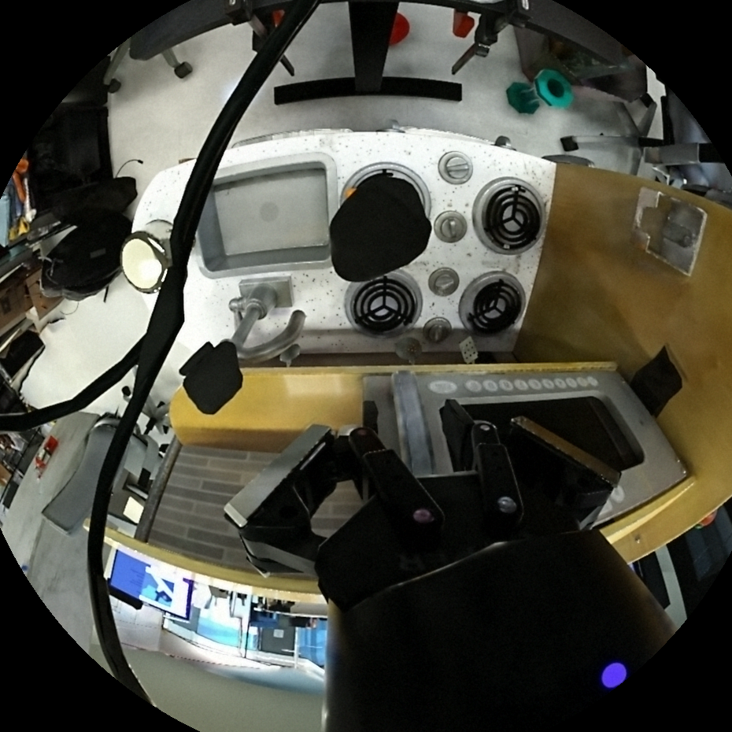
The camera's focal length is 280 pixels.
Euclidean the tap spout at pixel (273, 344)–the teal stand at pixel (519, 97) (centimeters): 109.4
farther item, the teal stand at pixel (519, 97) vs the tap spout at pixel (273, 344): teal stand
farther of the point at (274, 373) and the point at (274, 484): point at (274, 373)
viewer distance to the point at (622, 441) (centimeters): 17.9
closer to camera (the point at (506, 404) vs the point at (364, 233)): point at (364, 233)
